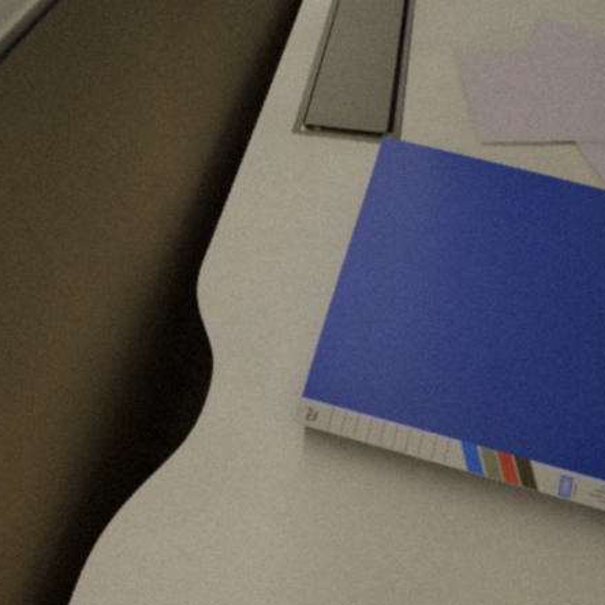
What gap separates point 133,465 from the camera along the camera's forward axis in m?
0.590

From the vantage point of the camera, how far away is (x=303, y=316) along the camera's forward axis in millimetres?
542

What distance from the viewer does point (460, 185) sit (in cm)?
45.7

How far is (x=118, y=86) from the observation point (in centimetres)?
43.8

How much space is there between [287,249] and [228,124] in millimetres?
222

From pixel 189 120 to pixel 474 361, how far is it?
383mm

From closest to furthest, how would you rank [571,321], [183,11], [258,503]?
[571,321]
[258,503]
[183,11]

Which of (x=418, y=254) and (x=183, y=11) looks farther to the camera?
(x=183, y=11)

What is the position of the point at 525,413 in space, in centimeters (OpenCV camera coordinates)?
(18.0, 8.4, 41.3)

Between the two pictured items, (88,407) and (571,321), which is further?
(88,407)

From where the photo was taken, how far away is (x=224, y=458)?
48.3 cm

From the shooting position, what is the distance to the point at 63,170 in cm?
39.5

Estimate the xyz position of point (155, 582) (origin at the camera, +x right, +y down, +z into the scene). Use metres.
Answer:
(-0.093, 0.188, 0.446)

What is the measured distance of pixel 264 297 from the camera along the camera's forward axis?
557 millimetres

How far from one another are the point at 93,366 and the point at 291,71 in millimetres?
482

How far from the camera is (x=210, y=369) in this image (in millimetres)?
782

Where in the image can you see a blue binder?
(493,353)

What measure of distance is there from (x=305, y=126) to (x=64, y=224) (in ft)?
1.203
